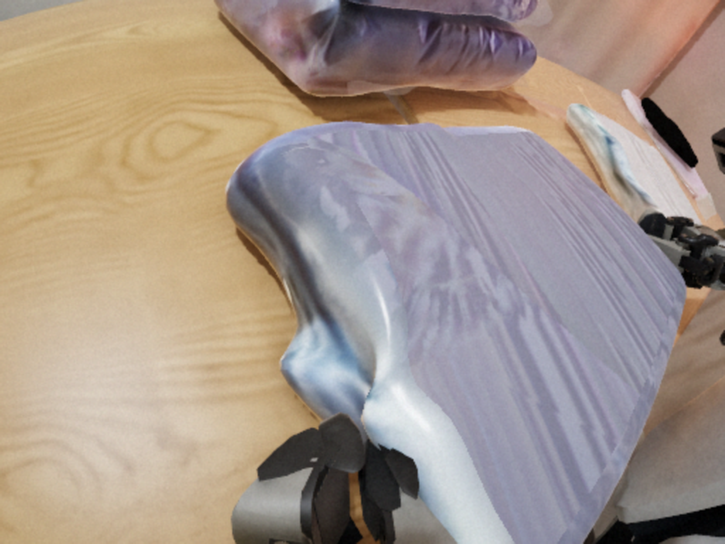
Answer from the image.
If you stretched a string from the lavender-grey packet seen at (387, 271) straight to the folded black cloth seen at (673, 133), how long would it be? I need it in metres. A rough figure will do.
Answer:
1.11 m
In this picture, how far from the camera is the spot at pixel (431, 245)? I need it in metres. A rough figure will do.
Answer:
0.14 m
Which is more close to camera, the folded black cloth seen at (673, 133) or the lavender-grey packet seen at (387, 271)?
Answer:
The lavender-grey packet
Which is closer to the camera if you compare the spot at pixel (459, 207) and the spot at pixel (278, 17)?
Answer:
The spot at pixel (459, 207)
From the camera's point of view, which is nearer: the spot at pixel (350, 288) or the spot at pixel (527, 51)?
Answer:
The spot at pixel (350, 288)
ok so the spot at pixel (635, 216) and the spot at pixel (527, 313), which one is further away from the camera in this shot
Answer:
The spot at pixel (635, 216)
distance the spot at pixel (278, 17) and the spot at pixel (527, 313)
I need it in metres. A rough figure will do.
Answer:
0.26 m
